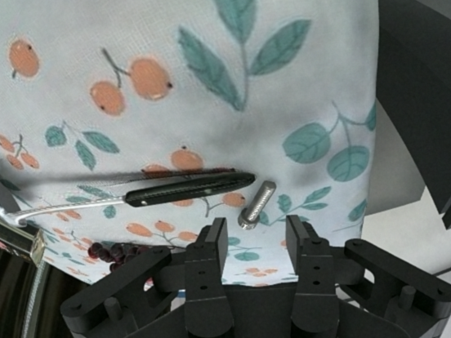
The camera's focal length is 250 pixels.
distance camera to the ladle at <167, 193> ... 0.154 m
gripper-frame vertical shift to the ladle ... 0.023 m up
the surface at <102, 222> ahead of fingertips along the gripper's pointing direction ... 0.069 m
the surface at <102, 222> horizontal side vs hand ... Left
side offset from the gripper to the ladle ... 0.057 m left
